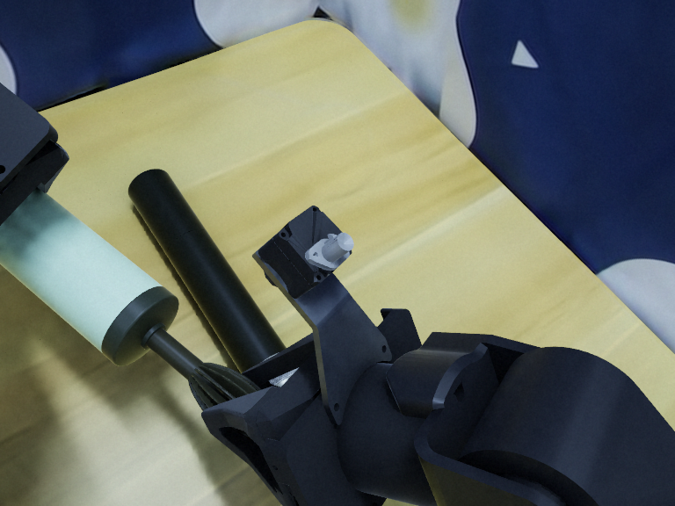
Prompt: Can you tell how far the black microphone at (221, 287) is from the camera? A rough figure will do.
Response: about 17 inches

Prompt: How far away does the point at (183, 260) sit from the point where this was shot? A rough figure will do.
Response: about 18 inches

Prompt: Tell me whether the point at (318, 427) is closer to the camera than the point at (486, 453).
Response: no

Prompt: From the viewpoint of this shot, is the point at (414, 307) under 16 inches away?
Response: no

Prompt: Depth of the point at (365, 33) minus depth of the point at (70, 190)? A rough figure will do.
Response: about 8 inches

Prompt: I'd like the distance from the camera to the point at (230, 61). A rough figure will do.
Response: about 25 inches

